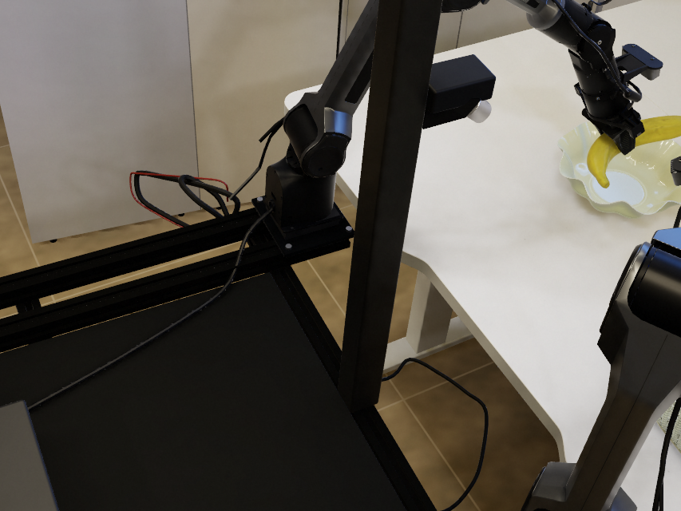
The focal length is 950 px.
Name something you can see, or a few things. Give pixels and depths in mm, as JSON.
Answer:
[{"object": "yellow banana", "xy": [654, 128], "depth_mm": 1448}]

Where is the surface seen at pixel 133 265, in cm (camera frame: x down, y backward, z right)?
(1.4, -132.8, -28.8)

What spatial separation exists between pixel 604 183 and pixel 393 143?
2.041ft

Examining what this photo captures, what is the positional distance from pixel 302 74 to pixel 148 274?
1.999 feet

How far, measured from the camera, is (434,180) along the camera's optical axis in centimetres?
149.0

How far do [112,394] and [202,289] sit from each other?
0.204m

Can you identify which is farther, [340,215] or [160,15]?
[160,15]

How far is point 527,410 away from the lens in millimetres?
2107

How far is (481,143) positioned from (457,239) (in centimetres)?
23.6

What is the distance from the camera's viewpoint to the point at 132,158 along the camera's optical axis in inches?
89.34

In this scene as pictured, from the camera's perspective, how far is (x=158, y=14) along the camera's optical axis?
202.3 cm

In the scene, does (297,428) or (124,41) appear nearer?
(297,428)

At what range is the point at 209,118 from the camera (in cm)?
226.4

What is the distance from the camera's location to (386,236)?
0.973 m

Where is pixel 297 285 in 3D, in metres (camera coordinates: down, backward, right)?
(0.042, -1.337, -0.060)

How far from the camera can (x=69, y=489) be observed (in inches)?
42.85

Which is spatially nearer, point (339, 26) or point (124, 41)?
point (124, 41)

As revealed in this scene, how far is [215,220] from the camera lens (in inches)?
54.04
